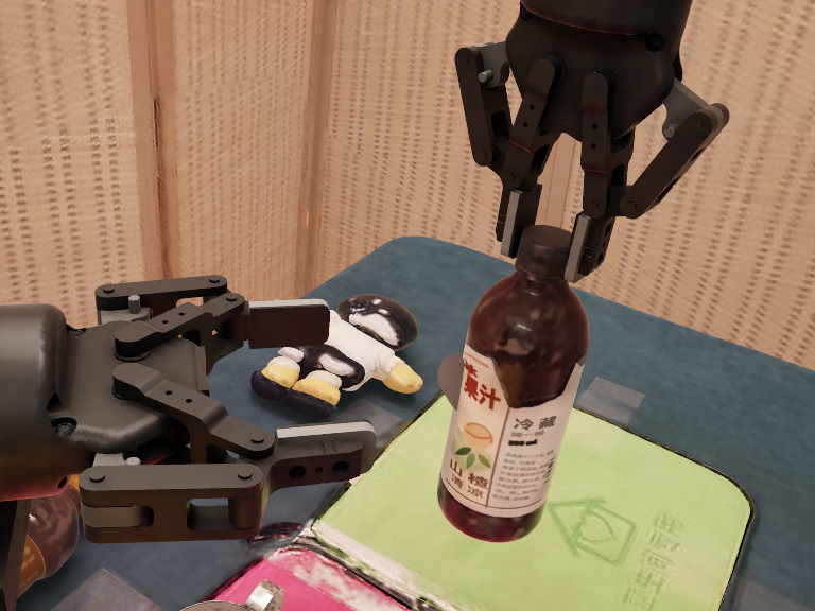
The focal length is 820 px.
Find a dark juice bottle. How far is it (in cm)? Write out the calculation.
Position in the image: (524, 414)
Edges: (441, 388), (567, 423)
Size in pixels = √((567 - 441)² + (423 - 388)²) = 131 px
Actual size ≈ 7.3 cm
Depth = focal length × actual size / size in pixels = 820 × 7.3 / 131 = 45.7 cm
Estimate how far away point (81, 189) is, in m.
1.077
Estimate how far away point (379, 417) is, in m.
0.757
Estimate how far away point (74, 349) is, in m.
0.329
